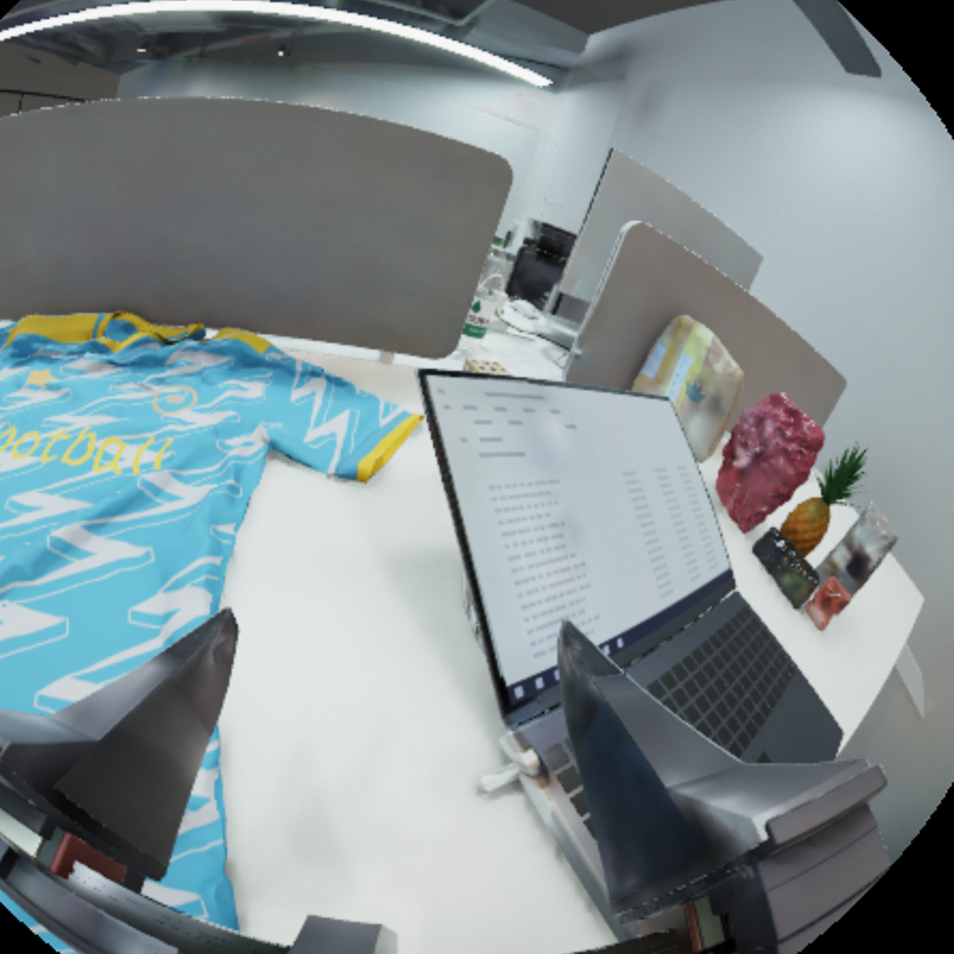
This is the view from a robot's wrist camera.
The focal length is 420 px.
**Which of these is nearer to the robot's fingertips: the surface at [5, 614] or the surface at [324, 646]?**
The surface at [324, 646].

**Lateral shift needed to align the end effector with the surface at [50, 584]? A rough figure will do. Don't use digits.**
Ten inches to the left.

